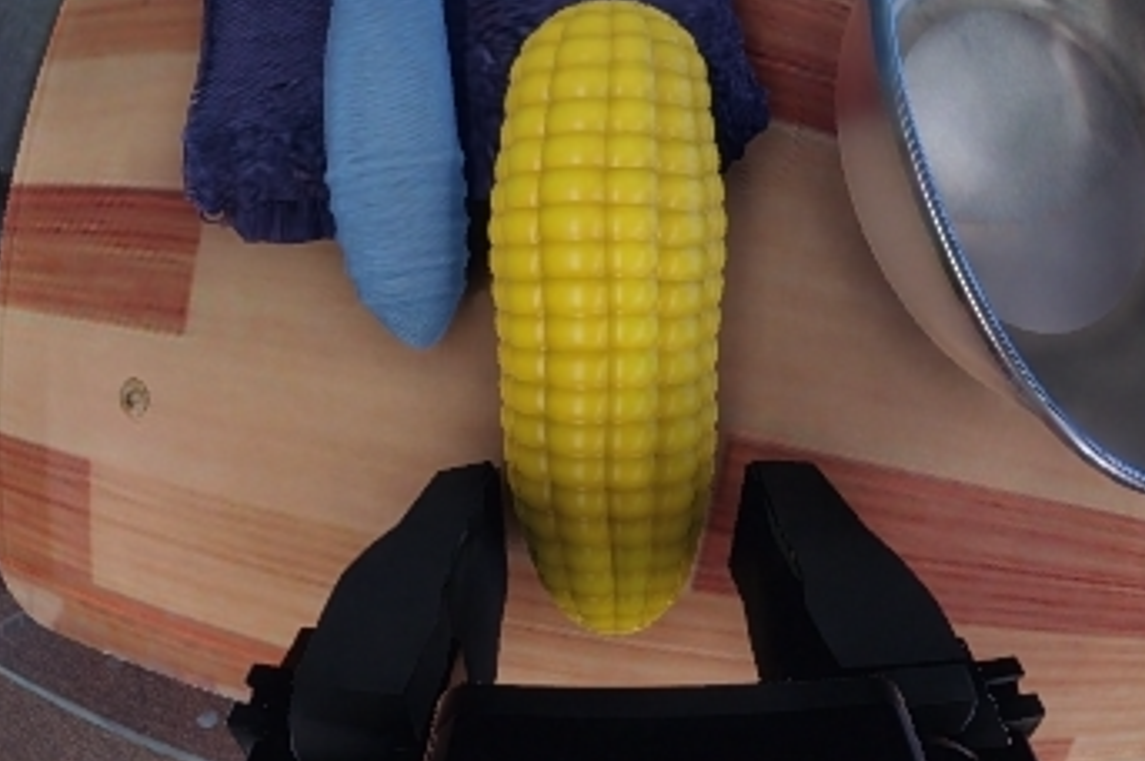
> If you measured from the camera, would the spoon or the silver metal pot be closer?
the spoon
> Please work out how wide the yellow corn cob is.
0.030 m
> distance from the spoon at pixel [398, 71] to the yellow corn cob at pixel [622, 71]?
0.037 m
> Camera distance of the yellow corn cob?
0.072 m
